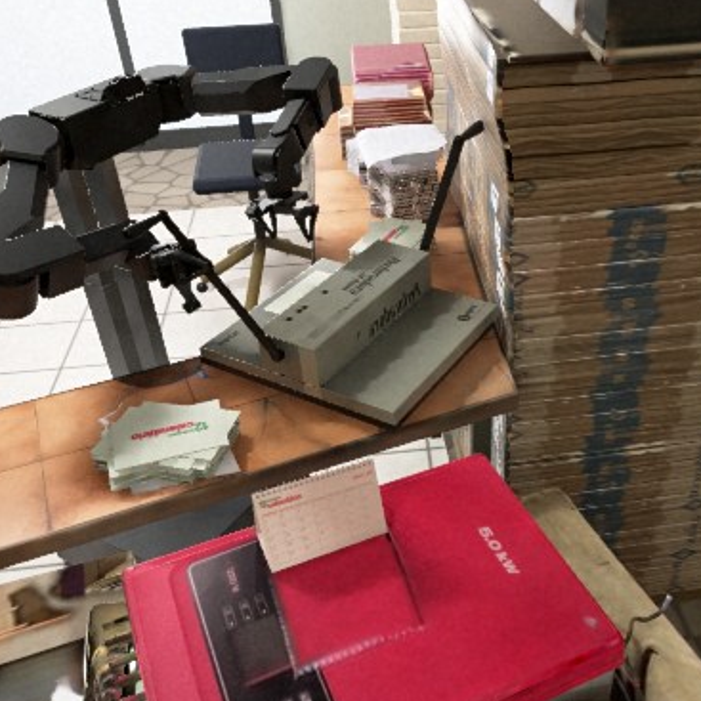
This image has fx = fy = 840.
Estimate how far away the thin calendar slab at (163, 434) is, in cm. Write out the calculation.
True span ≈ 19.7 cm
Edge pixels: (113, 447), (223, 421)
Span in pixels = √((223 - 113)² + (447 - 421)²) = 113 px
Distance = focal length × true span / span in pixels = 840 × 19.7 / 113 = 146.4 cm
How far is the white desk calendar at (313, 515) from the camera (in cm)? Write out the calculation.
True span ≈ 19.7 cm
Edge pixels: (258, 534), (379, 494)
Span in pixels = √((379 - 258)² + (534 - 494)²) = 127 px
Distance = focal length × true span / span in pixels = 840 × 19.7 / 127 = 130.3 cm
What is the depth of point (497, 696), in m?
1.132
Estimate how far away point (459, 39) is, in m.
1.872
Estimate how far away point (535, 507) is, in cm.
167.0
